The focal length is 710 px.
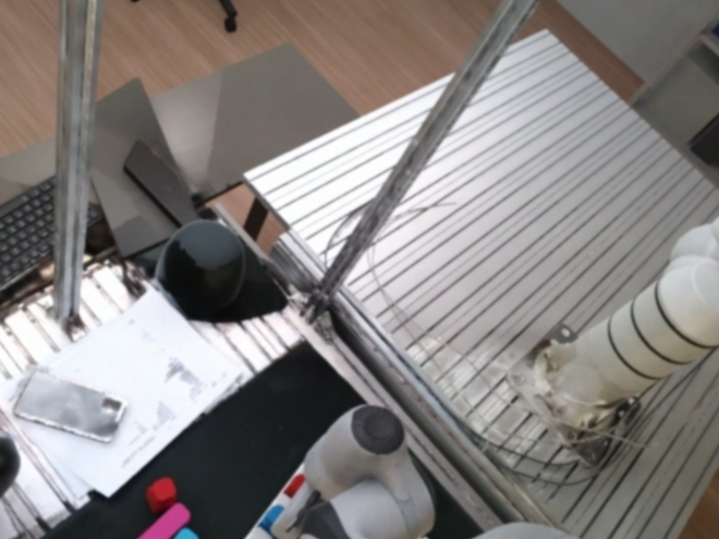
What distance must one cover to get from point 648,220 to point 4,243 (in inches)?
56.72

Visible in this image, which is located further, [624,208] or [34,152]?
[624,208]

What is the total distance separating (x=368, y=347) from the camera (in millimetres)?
1292

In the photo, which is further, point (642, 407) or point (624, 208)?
point (624, 208)

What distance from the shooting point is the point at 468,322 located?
138.3cm

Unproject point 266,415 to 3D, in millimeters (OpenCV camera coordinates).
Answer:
(-158, 248, 1198)

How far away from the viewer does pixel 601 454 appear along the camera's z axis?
1.301 metres

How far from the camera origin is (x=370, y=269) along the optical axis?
1355 mm

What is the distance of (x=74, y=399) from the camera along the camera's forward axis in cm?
108.5

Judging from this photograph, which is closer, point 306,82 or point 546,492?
point 546,492

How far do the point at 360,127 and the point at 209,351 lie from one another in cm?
63.0

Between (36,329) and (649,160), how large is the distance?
1564mm

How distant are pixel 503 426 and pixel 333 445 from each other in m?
0.492

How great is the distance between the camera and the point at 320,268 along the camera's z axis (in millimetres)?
1322

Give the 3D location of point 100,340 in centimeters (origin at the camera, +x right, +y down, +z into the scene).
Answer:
(-42.4, 11.6, 115.8)

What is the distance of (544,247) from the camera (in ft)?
5.155

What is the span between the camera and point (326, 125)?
65.01 inches
